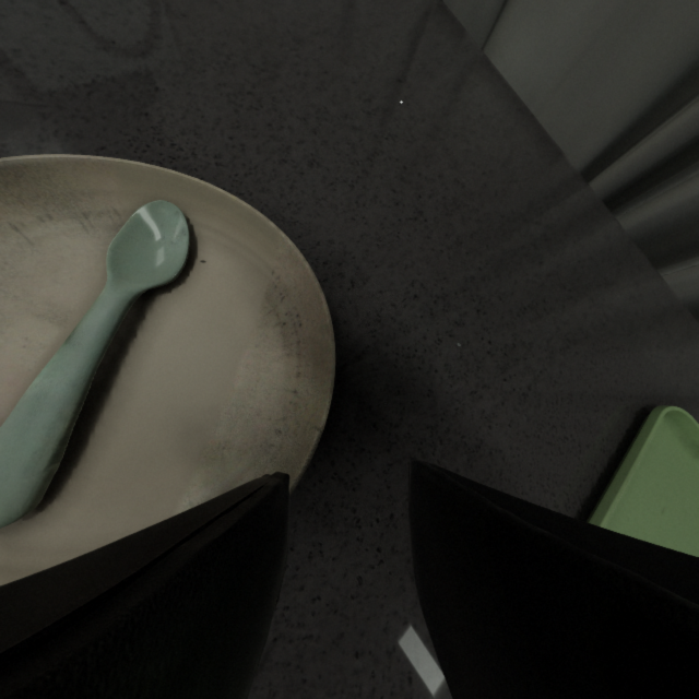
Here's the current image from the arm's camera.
Operator: Where along the depth axis is the plastic spoon @ (23, 481), counting from the camera in meters? Digits only.
Robot: 0.083
Operator: Let me know the depth of the spot at (35, 201). Report lengths in meters. Digits only.
Robot: 0.101
Operator: Find the distance between the spot at (680, 620) and the camera. Report lengths in meters. Digits only.
Robot: 0.011
Operator: What's the 3D distance the spot at (64, 338) to the plastic spoon @ (23, 481) in meters? Digits only.
Robot: 0.062
Operator: Does the spot at (62, 189) lie beyond 0.05 metres of the camera?
Robot: yep
Operator: Check whether the distance from the camera to the spot at (269, 366) is below 0.08 metres.
Robot: nope
Operator: What's the range from the camera to the spot at (64, 338) in meters? Digits only.
Robot: 0.104
